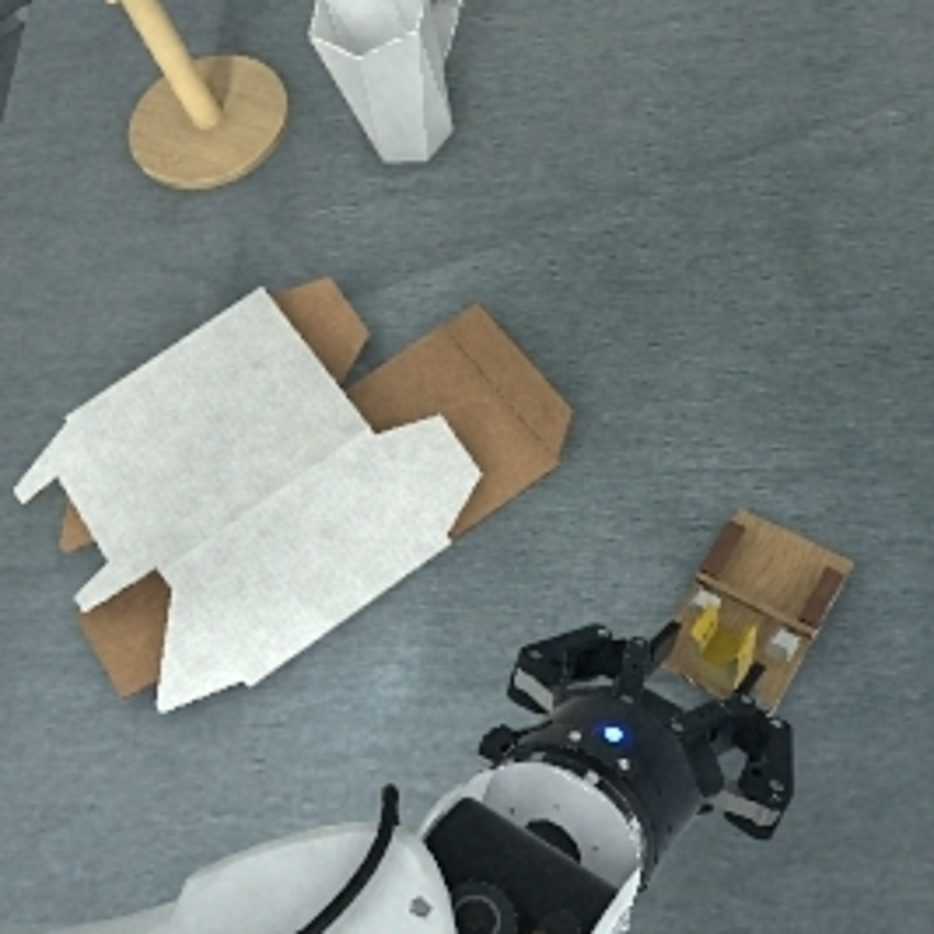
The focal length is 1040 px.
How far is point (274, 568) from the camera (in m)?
0.601
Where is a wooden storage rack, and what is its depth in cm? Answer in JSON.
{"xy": [222, 145], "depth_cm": 75.2}
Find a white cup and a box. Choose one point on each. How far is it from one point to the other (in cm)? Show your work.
White cup: pixel (393, 22), depth ≈ 69.6 cm
Box: pixel (355, 487), depth ≈ 60.6 cm
Offset across the image ≈ 32.1 cm
Depth offset = 69.6 − 60.6 = 9.0 cm
Straight-line distance = √(offset across the image² + depth offset²) = √(32.1² + 9.0²) = 33.3 cm
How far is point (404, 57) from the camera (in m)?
0.648
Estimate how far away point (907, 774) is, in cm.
54.2
